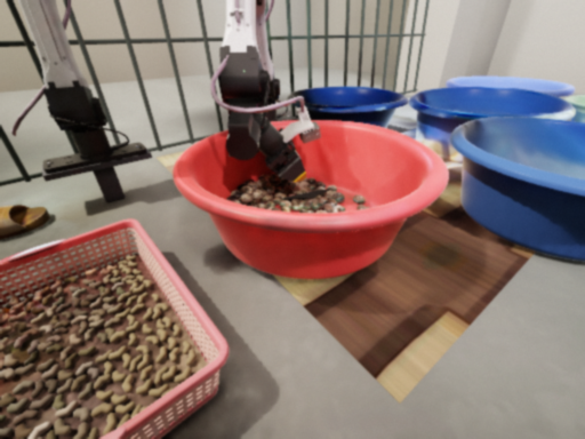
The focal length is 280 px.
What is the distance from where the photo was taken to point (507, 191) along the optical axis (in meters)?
0.478

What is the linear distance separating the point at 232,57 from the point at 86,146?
0.382 m

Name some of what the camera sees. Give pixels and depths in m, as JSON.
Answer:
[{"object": "yellow-brown slipper", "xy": [24, 221], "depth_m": 0.591}, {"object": "red plastic basket", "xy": [183, 303], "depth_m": 0.349}]

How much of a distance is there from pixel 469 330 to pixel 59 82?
805mm

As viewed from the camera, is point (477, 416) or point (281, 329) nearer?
point (477, 416)

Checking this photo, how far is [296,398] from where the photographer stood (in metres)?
0.311

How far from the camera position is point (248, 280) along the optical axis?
462mm

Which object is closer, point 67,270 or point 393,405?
point 393,405

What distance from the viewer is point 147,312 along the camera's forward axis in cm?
38.0

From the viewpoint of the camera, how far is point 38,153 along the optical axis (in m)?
0.988

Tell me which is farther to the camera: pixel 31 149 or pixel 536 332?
pixel 31 149

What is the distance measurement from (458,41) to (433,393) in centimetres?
194.3

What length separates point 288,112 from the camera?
4.807 ft

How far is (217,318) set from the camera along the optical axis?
40.1 cm

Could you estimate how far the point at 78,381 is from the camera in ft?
1.007

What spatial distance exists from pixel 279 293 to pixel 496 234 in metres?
0.432

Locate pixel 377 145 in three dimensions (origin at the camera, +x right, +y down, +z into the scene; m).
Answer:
(0.187, -0.162, 0.618)

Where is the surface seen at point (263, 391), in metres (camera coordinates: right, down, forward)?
(-0.033, 0.194, 0.317)
